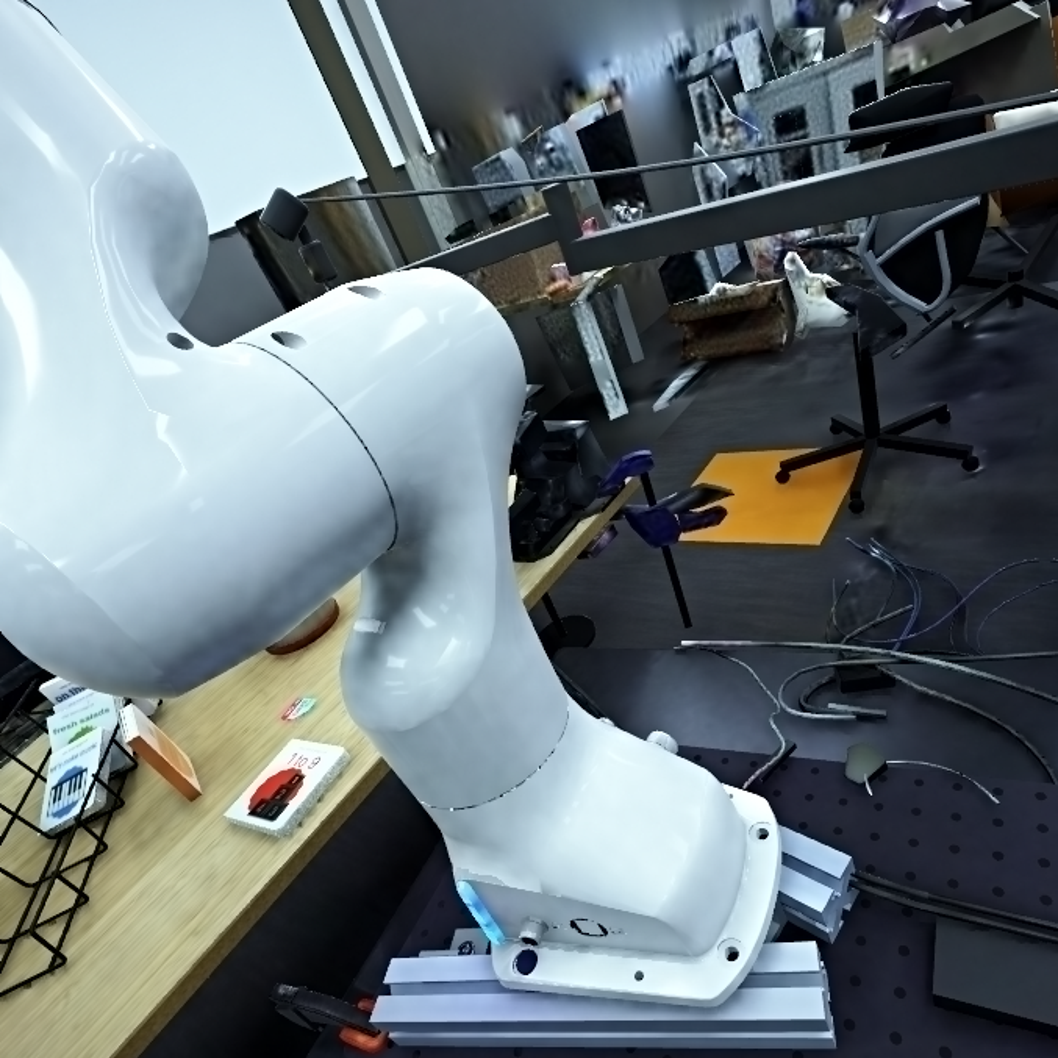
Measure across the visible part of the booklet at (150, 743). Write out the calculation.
Actual size ≈ 12.8 cm
Edges: (117, 711), (201, 792)
Apparent size = √((201 - 117)² + (792 - 711)²) = 117 px
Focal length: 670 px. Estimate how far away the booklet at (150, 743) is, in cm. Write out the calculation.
Depth = focal length × actual size / apparent size = 670 × 12.8 / 117 = 73.3 cm
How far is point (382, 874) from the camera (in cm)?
155.5
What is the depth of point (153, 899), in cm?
62.9
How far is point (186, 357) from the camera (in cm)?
24.8
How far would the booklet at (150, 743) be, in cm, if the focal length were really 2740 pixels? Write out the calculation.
Depth = focal length × actual size / apparent size = 2740 × 12.8 / 117 = 299.8 cm
